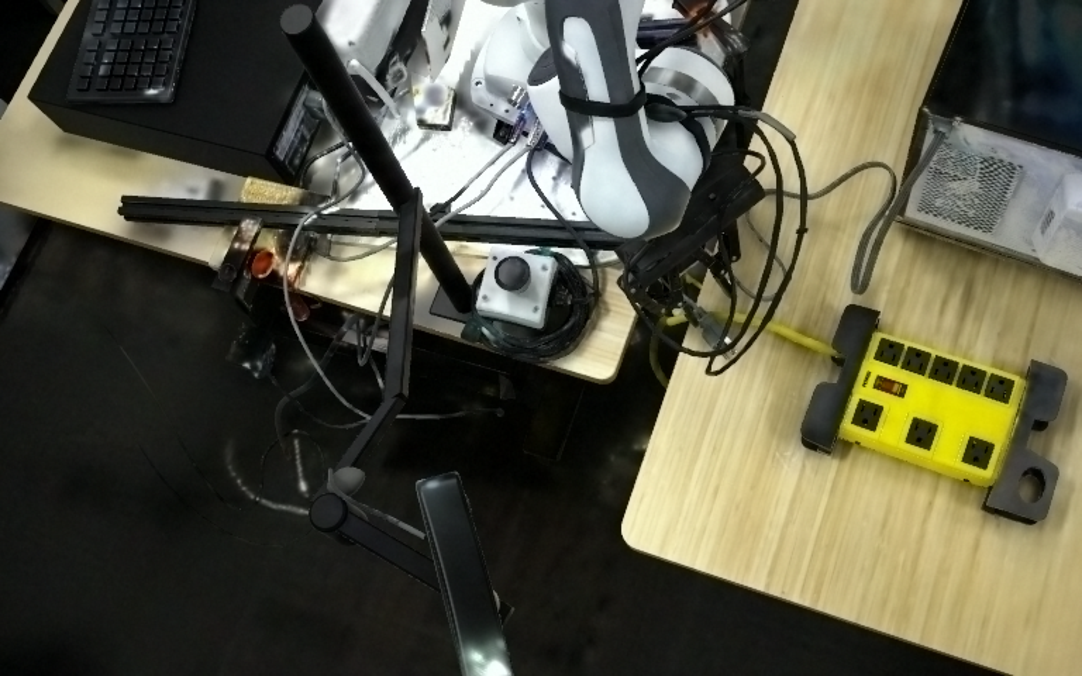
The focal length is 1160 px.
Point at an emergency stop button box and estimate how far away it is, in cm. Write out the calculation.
Pixel: (529, 296)
Opposite edges: (482, 280), (570, 299)
Apparent span = sqrt((570 - 482)**2 + (299 - 280)**2) = 90 px
Actual span ~ 10.2 cm
Depth = focal length * actual span / apparent span = 1160 * 10.2 / 90 = 131.5 cm
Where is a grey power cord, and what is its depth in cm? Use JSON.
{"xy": [867, 234], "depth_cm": 126.1}
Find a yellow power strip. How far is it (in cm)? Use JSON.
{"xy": [988, 414], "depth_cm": 118.0}
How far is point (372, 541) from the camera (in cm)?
95.3
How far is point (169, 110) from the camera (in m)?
1.442
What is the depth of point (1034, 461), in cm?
115.5
